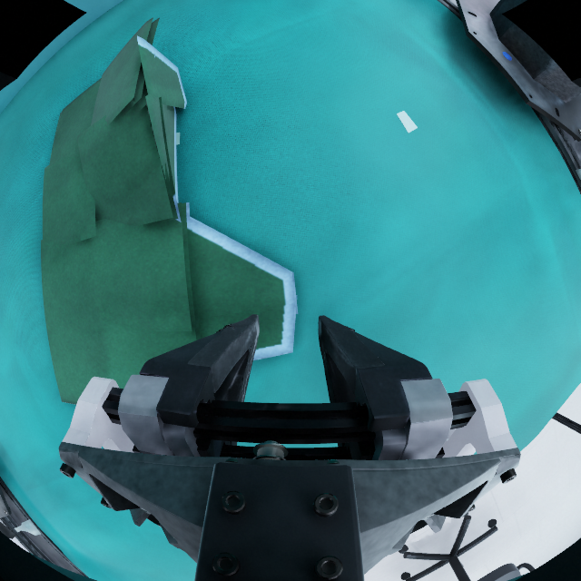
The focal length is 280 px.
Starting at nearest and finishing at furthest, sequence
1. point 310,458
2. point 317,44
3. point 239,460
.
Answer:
point 239,460 < point 310,458 < point 317,44

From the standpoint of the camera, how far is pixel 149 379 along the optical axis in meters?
0.080

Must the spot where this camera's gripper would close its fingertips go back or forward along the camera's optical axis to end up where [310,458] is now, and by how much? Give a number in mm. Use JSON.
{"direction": "back", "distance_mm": 62}

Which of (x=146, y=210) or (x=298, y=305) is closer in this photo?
(x=146, y=210)

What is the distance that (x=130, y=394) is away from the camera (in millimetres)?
73

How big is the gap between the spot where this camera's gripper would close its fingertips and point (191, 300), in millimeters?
70

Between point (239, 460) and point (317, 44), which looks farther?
point (317, 44)

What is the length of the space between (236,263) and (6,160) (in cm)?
33.8

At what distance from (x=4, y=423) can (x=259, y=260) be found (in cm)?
40.0

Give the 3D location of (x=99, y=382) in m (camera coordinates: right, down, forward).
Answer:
(-0.071, 0.034, 0.085)

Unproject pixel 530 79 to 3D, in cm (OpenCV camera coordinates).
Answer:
(22.8, -20.0, 14.4)

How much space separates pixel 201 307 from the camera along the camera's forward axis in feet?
0.622

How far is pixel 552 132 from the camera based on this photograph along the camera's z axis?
17.3 centimetres

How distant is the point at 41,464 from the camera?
0.204 metres

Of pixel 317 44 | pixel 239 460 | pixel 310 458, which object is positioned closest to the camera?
pixel 239 460

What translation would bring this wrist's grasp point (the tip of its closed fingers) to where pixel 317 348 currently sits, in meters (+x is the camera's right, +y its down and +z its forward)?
(0.020, 0.023, 0.034)

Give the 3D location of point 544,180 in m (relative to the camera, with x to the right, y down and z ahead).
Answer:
(0.255, -0.111, 0.189)

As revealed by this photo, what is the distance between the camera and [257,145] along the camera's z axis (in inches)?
7.53

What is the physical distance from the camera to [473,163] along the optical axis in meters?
0.190

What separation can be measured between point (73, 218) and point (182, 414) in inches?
8.01

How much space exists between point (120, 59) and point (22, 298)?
24.1cm

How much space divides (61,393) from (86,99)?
27.2 cm

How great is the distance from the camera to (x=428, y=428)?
0.221ft

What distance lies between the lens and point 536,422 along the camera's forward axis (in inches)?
7.71

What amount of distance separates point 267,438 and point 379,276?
144 mm

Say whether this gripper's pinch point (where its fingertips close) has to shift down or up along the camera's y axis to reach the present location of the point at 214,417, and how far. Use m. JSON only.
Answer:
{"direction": "down", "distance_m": 0.022}
